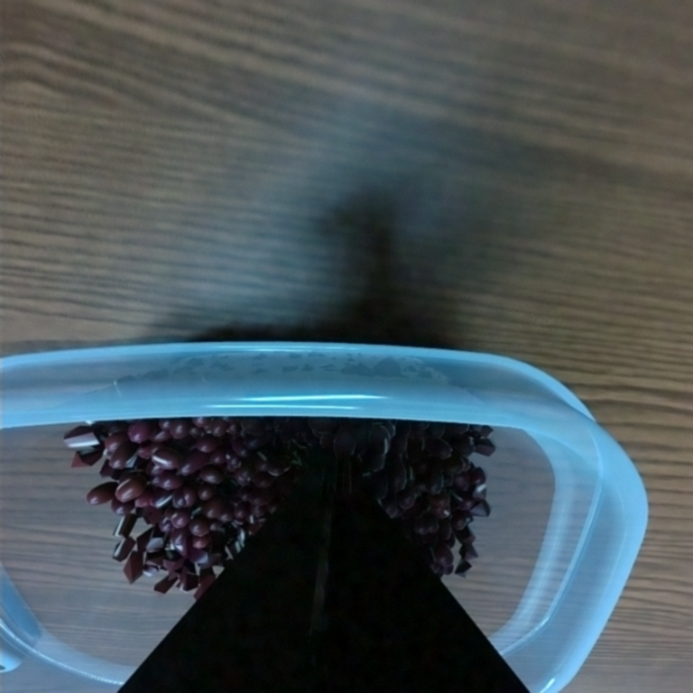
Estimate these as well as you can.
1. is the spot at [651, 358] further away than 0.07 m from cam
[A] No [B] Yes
[B] Yes
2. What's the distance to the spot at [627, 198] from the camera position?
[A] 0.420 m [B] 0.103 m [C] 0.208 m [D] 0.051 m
[B] 0.103 m
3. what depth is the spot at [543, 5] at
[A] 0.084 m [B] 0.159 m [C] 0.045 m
[A] 0.084 m
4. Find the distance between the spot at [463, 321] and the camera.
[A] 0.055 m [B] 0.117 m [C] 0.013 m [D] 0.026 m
[B] 0.117 m
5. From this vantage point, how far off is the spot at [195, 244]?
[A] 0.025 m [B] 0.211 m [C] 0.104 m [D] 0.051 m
[C] 0.104 m
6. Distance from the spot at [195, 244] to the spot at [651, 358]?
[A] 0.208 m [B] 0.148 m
[A] 0.208 m
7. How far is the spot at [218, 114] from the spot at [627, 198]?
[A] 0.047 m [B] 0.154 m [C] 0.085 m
[B] 0.154 m
